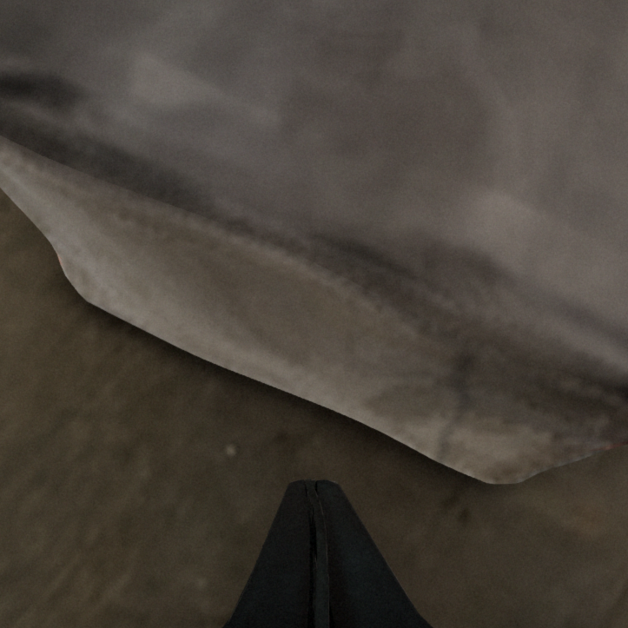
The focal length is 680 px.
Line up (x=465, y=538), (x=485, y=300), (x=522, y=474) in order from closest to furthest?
1. (x=485, y=300)
2. (x=522, y=474)
3. (x=465, y=538)

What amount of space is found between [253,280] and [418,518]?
0.085 m

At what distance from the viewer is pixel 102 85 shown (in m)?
0.071

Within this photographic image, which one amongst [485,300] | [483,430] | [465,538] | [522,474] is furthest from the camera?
[465,538]

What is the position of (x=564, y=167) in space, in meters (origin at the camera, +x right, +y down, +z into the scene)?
(0.025, -0.014, 0.068)

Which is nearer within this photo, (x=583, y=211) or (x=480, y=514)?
(x=583, y=211)

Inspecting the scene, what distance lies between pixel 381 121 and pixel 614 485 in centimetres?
11.4

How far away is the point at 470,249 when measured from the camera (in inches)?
2.63

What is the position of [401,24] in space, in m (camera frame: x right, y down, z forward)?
(0.009, -0.030, 0.071)

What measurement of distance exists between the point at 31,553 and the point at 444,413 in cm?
9.6

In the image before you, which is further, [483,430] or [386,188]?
[483,430]

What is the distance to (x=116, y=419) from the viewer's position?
0.149 m

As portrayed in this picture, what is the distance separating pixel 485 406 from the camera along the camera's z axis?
8.4 centimetres

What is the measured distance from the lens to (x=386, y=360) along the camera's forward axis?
8.3 centimetres

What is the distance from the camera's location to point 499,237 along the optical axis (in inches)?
2.63

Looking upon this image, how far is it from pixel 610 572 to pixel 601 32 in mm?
116

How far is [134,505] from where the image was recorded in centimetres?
14.4

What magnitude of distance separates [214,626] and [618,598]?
0.084 meters

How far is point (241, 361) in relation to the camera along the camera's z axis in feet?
0.419

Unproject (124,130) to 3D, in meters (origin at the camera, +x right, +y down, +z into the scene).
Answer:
(-0.020, -0.019, 0.071)

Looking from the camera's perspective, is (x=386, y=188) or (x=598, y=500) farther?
(x=598, y=500)

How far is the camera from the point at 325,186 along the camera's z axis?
0.071m

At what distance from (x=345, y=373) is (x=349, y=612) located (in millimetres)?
42
